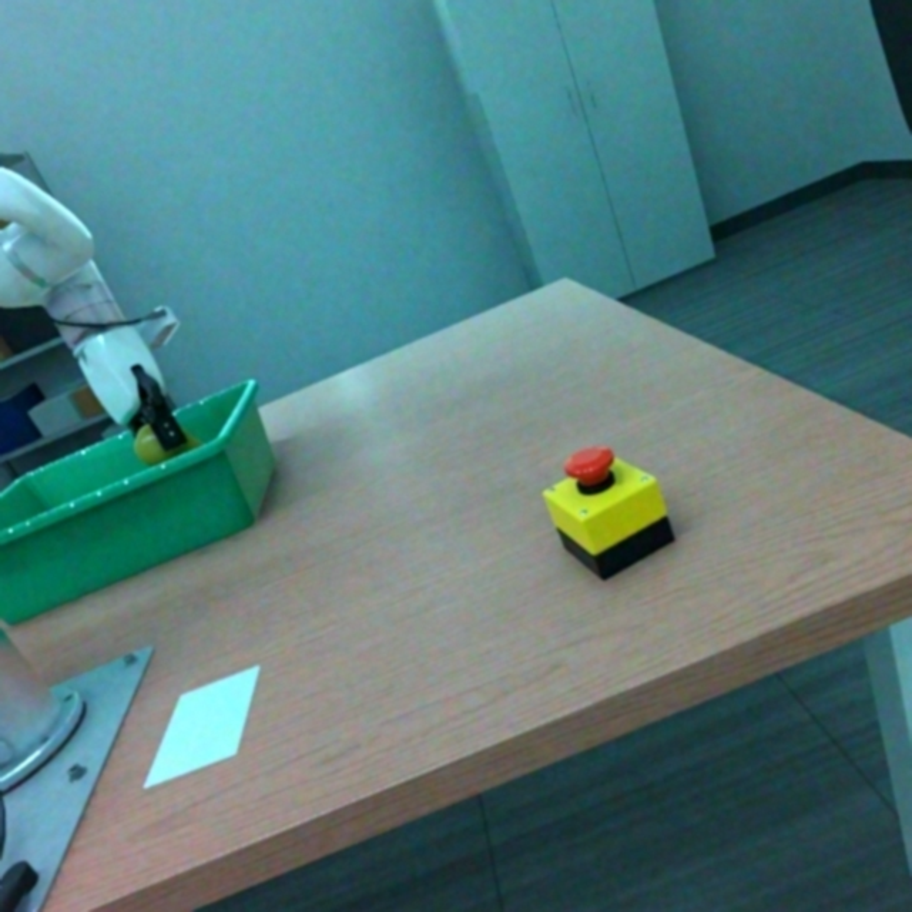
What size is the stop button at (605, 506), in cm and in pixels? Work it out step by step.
Actual span ≈ 9.6 cm
Opposite edges: (575, 453), (638, 562)
Span in pixels = √((638 - 575)² + (562 - 453)²) = 126 px
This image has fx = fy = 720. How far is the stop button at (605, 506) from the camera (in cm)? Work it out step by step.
Distance from the camera = focal length · actual span / span in pixels = 720 · 9.6 / 126 = 54.9 cm
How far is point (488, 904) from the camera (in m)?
1.16
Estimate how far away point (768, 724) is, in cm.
125.8
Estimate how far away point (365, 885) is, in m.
1.28
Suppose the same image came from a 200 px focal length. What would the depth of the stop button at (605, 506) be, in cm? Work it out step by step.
Distance from the camera = focal length · actual span / span in pixels = 200 · 9.6 / 126 = 15.2 cm
